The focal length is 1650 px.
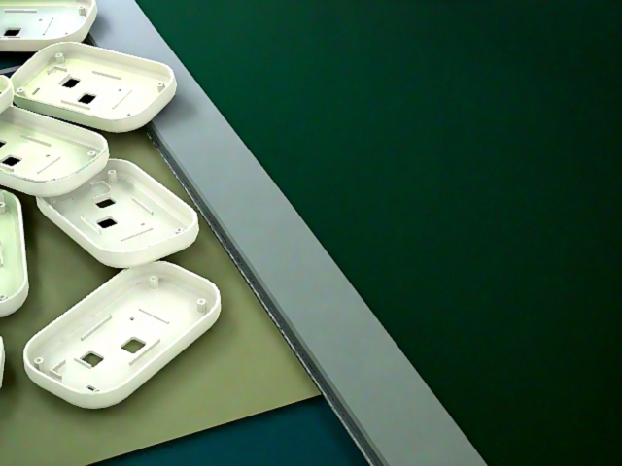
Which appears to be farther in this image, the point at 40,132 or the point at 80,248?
the point at 40,132

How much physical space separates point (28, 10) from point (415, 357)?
0.383 m

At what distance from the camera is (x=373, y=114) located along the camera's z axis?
36.98 inches

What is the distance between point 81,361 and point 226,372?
6.7cm

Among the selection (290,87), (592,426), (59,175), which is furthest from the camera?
(290,87)

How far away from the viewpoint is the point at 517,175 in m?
0.890

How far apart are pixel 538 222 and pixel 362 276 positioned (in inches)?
4.04

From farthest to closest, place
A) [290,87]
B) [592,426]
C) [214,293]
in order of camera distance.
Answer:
[290,87]
[214,293]
[592,426]

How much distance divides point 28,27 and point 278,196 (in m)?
0.234

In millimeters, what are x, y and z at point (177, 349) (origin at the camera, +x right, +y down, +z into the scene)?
(-61, 53, 760)

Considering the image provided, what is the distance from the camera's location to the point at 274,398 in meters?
0.743

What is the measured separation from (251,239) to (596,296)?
17.3cm

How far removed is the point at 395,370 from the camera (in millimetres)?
750

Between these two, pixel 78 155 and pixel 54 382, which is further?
pixel 78 155

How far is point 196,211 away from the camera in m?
0.859

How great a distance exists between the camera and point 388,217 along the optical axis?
2.817ft

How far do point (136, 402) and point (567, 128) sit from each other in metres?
0.320

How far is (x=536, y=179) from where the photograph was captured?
88.7 centimetres

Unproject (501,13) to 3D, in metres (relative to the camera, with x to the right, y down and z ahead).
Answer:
(0.119, -0.138, 1.034)

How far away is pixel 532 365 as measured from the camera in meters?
0.765

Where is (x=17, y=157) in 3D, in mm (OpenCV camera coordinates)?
(-156, -40, 879)

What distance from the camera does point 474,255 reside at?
83.2 centimetres

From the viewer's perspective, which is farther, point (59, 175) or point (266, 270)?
point (59, 175)
